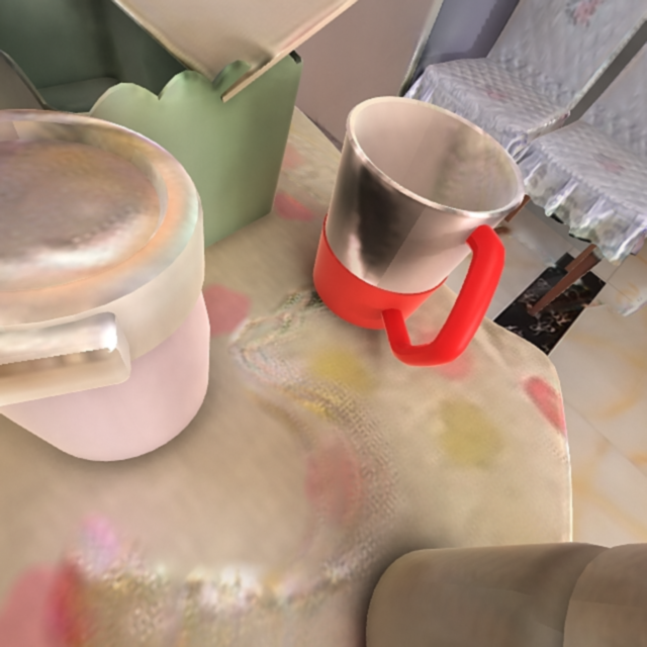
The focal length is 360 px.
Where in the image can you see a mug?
[380, 252]

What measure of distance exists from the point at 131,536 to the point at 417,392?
0.426ft

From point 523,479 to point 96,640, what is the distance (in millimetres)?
172

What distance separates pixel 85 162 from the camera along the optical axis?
82 mm

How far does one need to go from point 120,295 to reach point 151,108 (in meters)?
0.086

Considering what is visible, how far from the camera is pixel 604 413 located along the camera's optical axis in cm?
122.2

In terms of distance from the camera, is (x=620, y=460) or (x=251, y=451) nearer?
(x=251, y=451)

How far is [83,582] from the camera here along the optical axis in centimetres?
11.1

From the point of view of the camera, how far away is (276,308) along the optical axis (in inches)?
7.25

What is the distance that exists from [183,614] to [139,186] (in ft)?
0.415

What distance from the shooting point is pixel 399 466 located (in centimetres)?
15.6

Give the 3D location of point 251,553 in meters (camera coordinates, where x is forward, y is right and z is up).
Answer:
(0.126, -0.025, -0.081)

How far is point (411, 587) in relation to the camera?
0.105m

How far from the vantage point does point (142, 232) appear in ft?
0.247

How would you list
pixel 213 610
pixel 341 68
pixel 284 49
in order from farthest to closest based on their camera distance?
pixel 341 68
pixel 284 49
pixel 213 610

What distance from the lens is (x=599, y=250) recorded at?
1122 millimetres

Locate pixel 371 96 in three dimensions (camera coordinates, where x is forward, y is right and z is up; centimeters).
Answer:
(145.0, 19.4, 91.6)

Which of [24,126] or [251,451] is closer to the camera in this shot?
[24,126]
